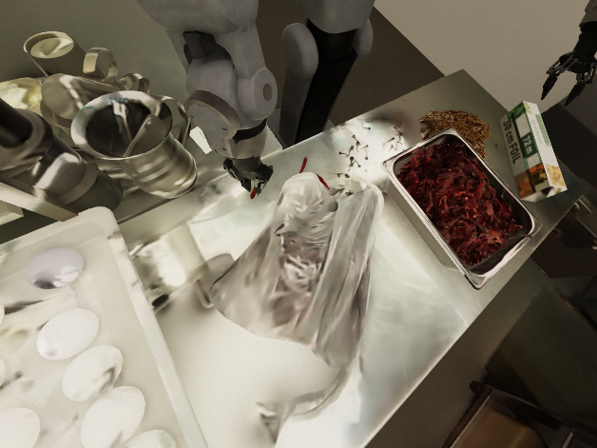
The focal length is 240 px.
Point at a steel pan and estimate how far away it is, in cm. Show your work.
Location: (401, 197)
Edge pixels: (405, 149), (507, 261)
Apparent span = sqrt((507 - 405)^2 + (261 - 149)^2) = 151 px
True span: about 33.4 cm
Depth = focal length * true span / apparent span = 240 * 33.4 / 151 = 53.1 cm
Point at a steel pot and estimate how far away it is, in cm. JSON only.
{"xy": [122, 137], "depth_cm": 43.7}
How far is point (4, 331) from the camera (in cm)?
39.5
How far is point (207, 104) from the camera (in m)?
0.24
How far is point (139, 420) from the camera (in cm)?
36.1
